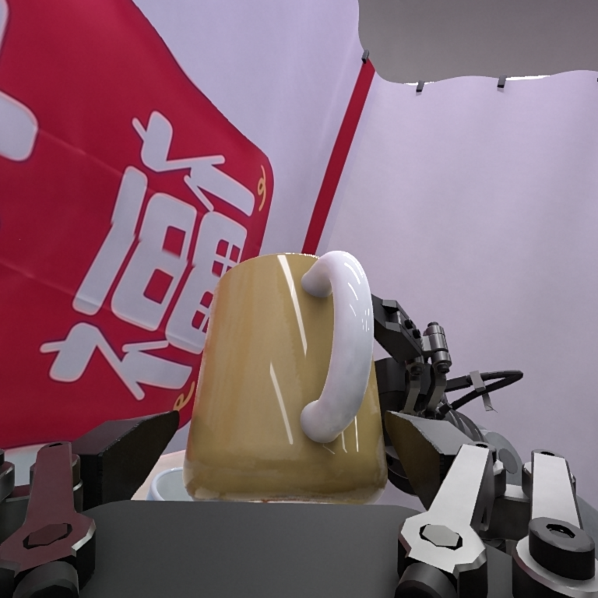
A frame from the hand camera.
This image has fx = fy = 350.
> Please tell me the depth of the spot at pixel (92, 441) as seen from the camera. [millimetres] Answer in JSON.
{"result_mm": 100}
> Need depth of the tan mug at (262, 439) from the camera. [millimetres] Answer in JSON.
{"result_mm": 118}
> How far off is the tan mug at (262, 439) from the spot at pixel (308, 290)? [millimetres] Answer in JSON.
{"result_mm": 64}
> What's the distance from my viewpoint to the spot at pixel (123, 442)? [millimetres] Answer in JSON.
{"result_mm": 103}
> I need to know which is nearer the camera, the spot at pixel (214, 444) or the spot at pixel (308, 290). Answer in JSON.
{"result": "spot at pixel (214, 444)"}
